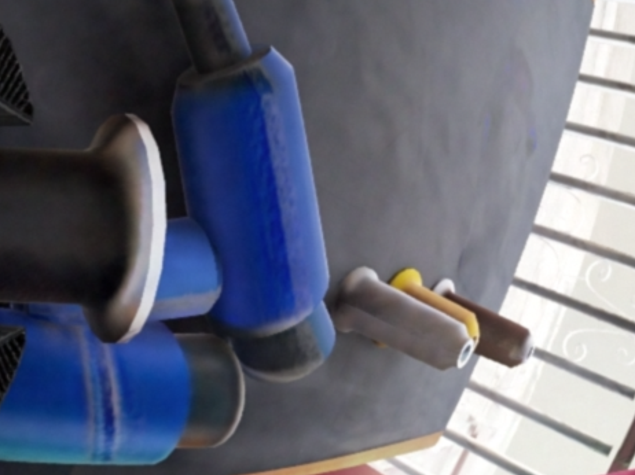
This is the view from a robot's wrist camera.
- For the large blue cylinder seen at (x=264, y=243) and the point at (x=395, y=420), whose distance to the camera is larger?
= point at (x=395, y=420)
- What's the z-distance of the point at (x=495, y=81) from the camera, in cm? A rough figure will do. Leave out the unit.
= 58
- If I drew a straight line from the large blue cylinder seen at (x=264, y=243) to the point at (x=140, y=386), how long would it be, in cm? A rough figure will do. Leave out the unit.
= 10
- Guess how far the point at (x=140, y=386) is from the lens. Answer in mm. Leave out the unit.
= 243
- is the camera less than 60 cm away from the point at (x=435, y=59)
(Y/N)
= Y.
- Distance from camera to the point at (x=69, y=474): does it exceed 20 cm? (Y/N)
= Y.
